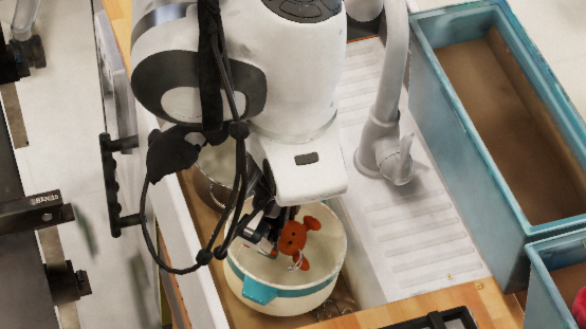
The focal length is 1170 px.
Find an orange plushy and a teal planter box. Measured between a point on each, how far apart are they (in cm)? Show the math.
Orange plushy: pixel (292, 238), depth ≈ 117.0 cm
Teal planter box: pixel (513, 97), depth ≈ 108.2 cm
Offset in the image plane ≈ 24.2 cm
Depth offset = 117.0 − 108.2 = 8.8 cm
Straight-line distance = √(offset in the image plane² + depth offset²) = √(24.2² + 8.8²) = 25.8 cm
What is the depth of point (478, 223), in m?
1.057
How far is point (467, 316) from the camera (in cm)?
106.1
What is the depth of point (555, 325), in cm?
93.6
